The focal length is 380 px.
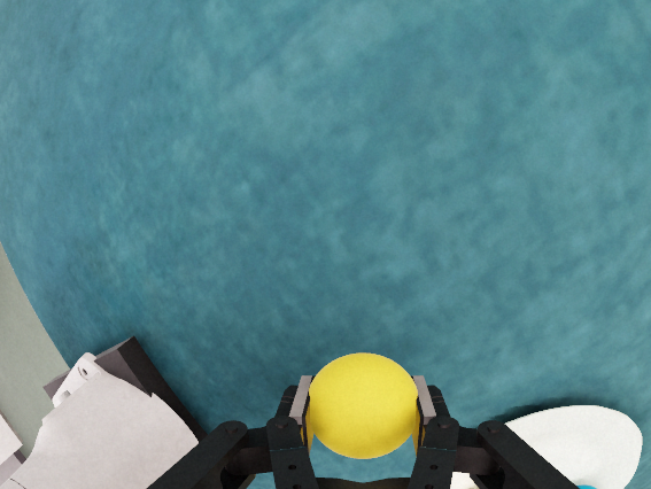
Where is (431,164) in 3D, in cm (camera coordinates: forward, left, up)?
(20.3, -6.0, 4.5)

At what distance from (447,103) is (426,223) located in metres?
0.070

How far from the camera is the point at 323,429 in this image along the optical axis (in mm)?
141

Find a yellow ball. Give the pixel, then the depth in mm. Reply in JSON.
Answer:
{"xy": [366, 409], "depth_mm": 134}

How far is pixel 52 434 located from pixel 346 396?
257mm

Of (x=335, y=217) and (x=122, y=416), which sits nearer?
(x=335, y=217)

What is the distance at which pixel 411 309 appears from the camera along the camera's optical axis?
0.231 metres

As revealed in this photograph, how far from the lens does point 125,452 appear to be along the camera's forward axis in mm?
236

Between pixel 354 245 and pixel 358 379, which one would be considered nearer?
pixel 358 379

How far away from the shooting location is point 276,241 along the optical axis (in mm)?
240

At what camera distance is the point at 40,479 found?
0.589ft

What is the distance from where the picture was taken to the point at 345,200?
0.726 feet

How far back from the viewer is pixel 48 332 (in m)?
0.345

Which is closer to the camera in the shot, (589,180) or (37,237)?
(589,180)

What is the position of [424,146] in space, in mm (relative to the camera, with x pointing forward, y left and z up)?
(201, -55, 55)

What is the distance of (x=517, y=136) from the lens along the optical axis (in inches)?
7.33

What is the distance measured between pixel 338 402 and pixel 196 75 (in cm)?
21.1

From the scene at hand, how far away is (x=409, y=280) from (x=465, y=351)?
0.212 ft
